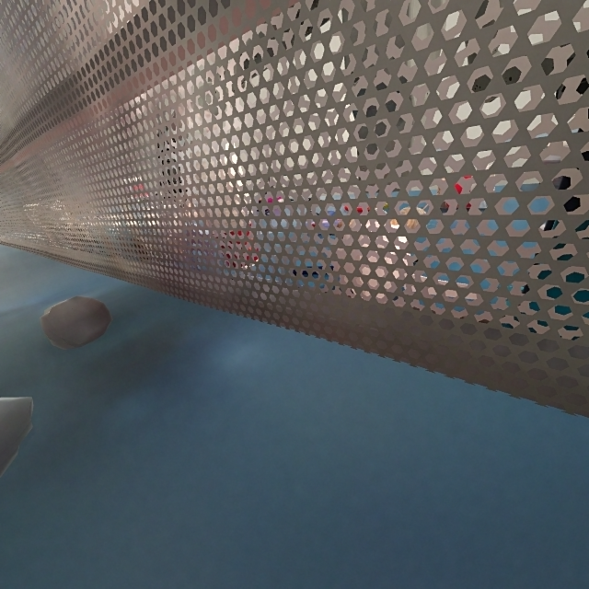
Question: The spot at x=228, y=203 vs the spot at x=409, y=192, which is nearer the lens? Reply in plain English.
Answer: Of the spot at x=228, y=203 and the spot at x=409, y=192, the camera is closer to the spot at x=228, y=203.

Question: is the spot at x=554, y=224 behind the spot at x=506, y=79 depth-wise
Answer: No

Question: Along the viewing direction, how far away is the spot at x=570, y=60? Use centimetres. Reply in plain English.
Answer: From the lens, the spot at x=570, y=60 is about 49.1 centimetres away.

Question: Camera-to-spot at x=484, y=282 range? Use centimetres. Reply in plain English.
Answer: The spot at x=484, y=282 sits 26.1 centimetres from the camera.

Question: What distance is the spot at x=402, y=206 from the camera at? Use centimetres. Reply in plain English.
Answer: The estimated depth of the spot at x=402, y=206 from the camera is 58.8 centimetres.

